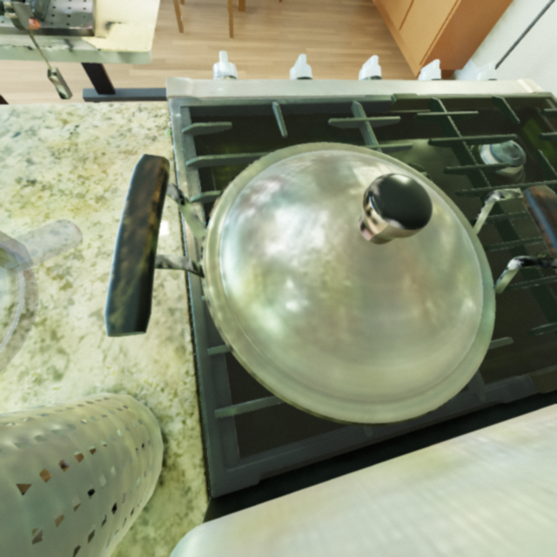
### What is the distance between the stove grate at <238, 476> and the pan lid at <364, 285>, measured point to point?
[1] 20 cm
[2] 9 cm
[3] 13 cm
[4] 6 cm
[1] 20 cm

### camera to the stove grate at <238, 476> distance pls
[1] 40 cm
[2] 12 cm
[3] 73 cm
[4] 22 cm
[4] 22 cm

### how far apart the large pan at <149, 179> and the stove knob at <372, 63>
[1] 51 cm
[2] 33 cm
[1] 51 cm

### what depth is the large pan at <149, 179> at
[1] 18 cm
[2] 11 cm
[1] 18 cm

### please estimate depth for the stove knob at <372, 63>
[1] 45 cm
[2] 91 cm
[1] 45 cm

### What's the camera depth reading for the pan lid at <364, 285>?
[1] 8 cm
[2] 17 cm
[2] 17 cm

